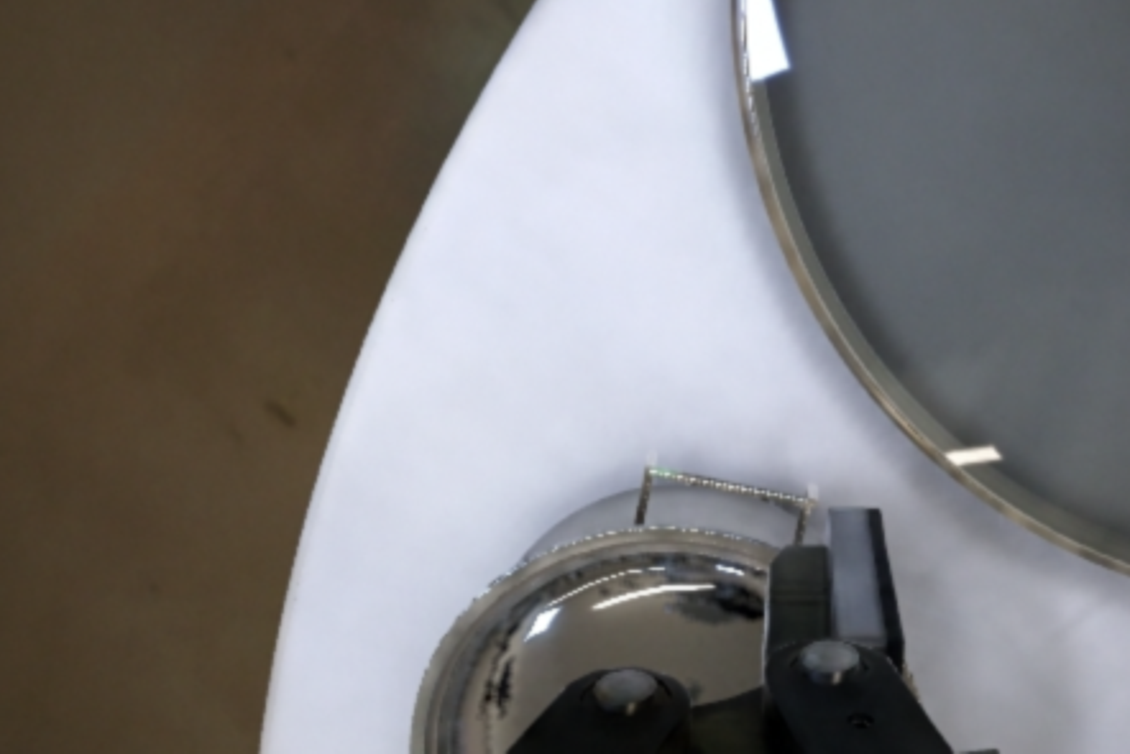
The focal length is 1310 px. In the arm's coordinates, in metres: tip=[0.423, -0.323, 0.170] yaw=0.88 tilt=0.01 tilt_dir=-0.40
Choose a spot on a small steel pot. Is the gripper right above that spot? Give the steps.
Small steel pot: pixel (758, 527)
Spot straight below the gripper: (955, 365)
Offset right in the image ≈ -0.037 m
Offset up in the image ≈ -0.035 m
Image right, in the arm's axes = (cos(yaw), sin(yaw)) = (cos(0.88), sin(0.88)) = (0.637, 0.771)
Image up, in the arm's axes = (-sin(yaw), cos(yaw)) = (-0.771, 0.637)
Move = offset right × image right + offset up × image up = -0.037 × (0.637, 0.771) + (-0.035) × (-0.771, 0.637) = (0.003, -0.051) m
Goal = tip + move = (0.423, -0.323) + (0.003, -0.051) = (0.426, -0.374) m
Distance to move = √(0.003² + (-0.051)²) = 0.051 m
Lined up (within 0.02 m)? 0.051 ≥ 0.02, so no
